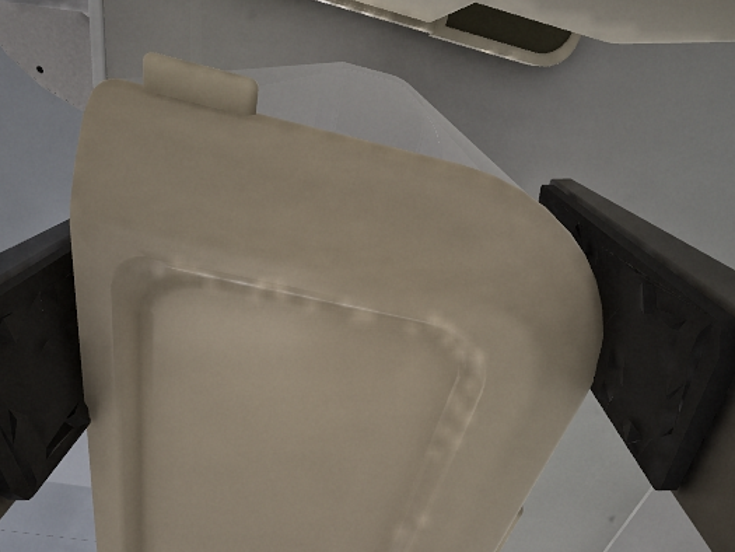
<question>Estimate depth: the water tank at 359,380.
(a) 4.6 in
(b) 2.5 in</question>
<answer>b</answer>
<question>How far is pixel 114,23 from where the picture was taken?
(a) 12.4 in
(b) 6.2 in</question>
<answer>a</answer>
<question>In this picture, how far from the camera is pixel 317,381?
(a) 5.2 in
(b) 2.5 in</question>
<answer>b</answer>
